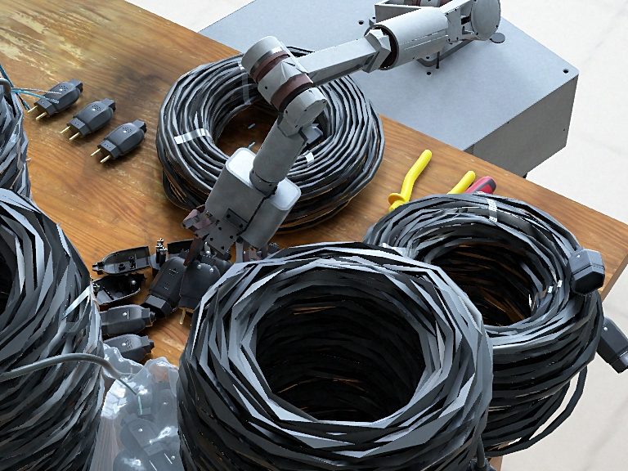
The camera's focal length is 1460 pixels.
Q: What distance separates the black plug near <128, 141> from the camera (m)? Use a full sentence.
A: Judging by eye, the black plug near <128, 141> is 2.02 metres from the camera.
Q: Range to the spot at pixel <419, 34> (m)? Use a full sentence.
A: Relative to the camera, the spot at pixel <419, 34> sits at a depth of 1.64 metres.
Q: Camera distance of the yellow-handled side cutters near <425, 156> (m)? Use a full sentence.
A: The image puts the yellow-handled side cutters near <425, 156> at a depth of 2.00 metres.
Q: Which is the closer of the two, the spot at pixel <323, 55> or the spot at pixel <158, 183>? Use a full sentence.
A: Weighing the spot at pixel <323, 55> against the spot at pixel <158, 183> for camera distance, the nearer is the spot at pixel <323, 55>.
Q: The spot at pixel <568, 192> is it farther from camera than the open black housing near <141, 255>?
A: Yes
